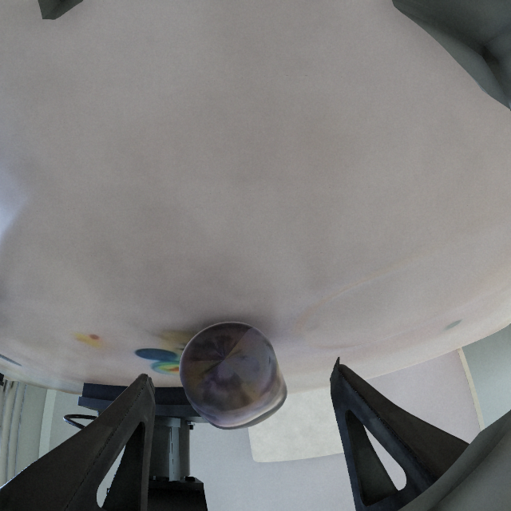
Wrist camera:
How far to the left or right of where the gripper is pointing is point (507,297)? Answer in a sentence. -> The left-right offset of point (507,297) with respect to the end effector is 19.8 cm to the right.
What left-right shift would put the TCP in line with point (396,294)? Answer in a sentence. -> The sideways correction needed to align the end effector with point (396,294) is 6.5 cm to the right.
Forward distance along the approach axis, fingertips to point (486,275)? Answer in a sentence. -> The remaining forward travel before the fingers are even with point (486,275) is 0.7 cm.
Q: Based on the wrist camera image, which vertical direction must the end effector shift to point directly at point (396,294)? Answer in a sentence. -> In the camera picture, the jaws need to travel toward point (396,294) by going up.
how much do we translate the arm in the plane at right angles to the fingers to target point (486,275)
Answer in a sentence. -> To line the gripper up with point (486,275), it should move 12.5 cm to the right and 3.8 cm up.
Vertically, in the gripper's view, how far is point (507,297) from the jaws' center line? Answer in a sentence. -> Measured in the wrist cam image, point (507,297)'s vertical distance from the end effector's aim line is 0.6 cm up.
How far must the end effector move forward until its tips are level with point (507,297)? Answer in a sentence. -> Counting only the direction the gripper points, point (507,297) is ahead of the jaw tips by 2.1 cm.
